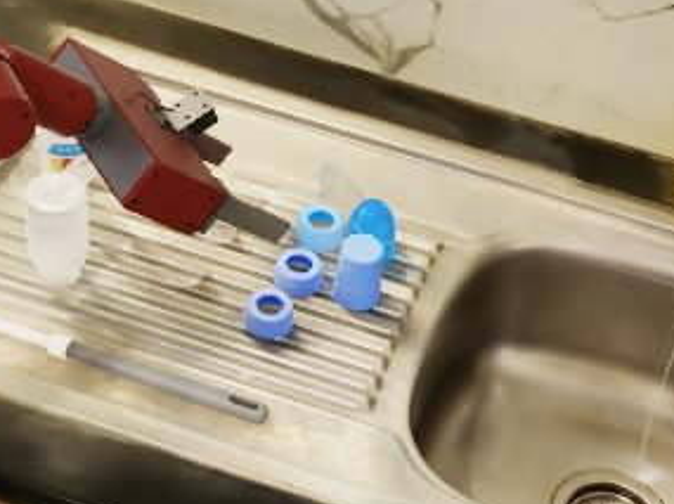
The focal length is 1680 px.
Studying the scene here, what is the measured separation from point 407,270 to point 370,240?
0.077 meters

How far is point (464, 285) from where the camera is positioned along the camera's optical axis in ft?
5.092

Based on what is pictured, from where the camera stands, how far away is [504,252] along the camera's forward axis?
1.578 m

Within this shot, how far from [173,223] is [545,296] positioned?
1.705 feet

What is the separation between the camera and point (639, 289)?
158.3 cm

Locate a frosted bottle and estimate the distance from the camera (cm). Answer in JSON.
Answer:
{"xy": [48, 237], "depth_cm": 144.3}

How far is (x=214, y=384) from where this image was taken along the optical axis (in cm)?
143.7

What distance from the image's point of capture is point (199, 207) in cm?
121.2

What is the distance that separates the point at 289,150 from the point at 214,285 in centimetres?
20.1

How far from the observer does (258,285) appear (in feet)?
4.988

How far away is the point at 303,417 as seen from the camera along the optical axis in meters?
1.419

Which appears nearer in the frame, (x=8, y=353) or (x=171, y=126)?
(x=171, y=126)

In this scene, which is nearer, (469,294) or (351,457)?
(351,457)

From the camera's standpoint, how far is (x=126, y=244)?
154.3cm

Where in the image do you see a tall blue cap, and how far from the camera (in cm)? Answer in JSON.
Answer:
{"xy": [360, 273], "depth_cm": 147.3}

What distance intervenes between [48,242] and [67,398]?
0.140 m

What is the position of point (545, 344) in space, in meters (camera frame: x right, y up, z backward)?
(0.206, -0.091, -1.665)

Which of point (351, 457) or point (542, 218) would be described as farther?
point (542, 218)

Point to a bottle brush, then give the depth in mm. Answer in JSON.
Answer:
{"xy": [159, 379], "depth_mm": 1411}

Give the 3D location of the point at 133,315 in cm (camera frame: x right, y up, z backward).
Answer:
(-17.9, -5.6, -148.5)
